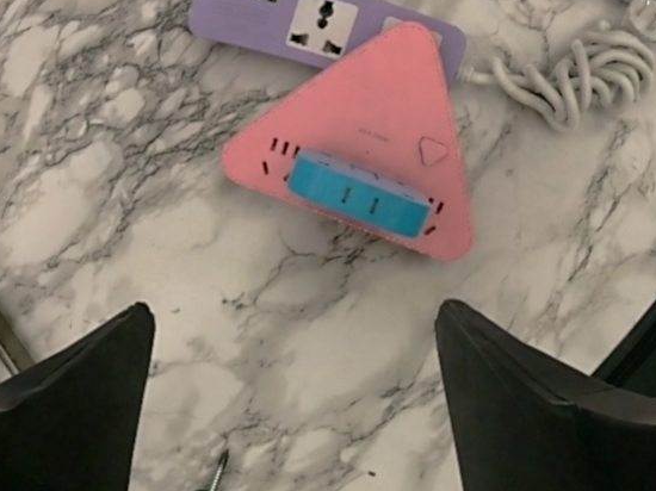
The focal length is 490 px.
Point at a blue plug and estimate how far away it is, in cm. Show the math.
Position in the image: (409, 203)
Opposite edges: (292, 167), (426, 218)
Apparent size = sqrt((426 - 292)**2 + (218 - 167)**2) = 143 px
Actual size ~ 6.3 cm
Depth = focal length * actual size / apparent size = 490 * 6.3 / 143 = 21.6 cm
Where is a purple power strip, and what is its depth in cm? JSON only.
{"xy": [302, 16], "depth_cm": 24.2}
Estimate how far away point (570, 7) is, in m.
0.280
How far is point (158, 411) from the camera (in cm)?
31.4
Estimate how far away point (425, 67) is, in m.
0.224
